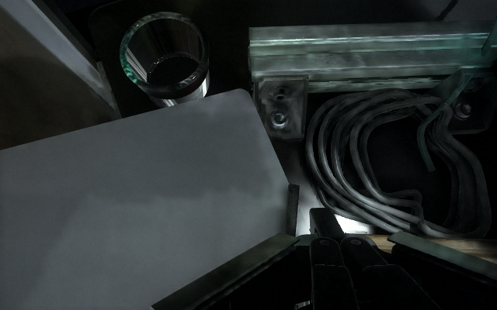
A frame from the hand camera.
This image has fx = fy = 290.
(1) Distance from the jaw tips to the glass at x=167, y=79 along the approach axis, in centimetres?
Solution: The glass at x=167, y=79 is 10.5 cm ahead.
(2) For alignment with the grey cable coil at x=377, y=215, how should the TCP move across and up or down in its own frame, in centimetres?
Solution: The gripper should go 5.5 cm right and 2.1 cm down.
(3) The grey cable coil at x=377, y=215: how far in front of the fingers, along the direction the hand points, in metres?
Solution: Something like 0.059 m.
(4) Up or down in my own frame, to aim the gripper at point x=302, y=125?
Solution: To aim directly at point x=302, y=125, the end effector must shift, in its own frame, up.
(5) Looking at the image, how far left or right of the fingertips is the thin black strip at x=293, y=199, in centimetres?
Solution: That's 1.1 cm left.
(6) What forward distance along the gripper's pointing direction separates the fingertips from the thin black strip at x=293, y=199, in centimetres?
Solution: 3.8 cm ahead.
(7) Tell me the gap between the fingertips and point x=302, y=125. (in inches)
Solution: Something like 3.6 in.
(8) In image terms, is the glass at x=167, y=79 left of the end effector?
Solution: Yep
